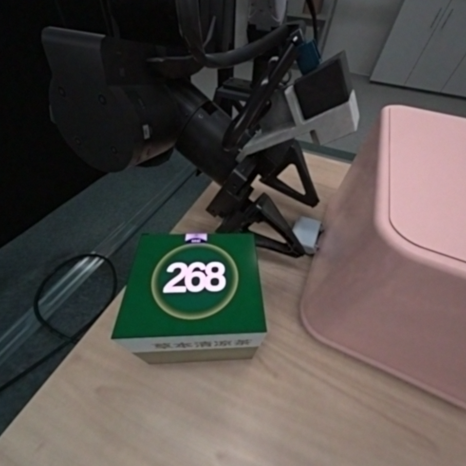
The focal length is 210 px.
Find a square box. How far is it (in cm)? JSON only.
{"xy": [175, 282], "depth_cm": 13.4}
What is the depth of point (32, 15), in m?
0.756
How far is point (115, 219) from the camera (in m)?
1.068
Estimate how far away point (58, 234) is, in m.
0.993
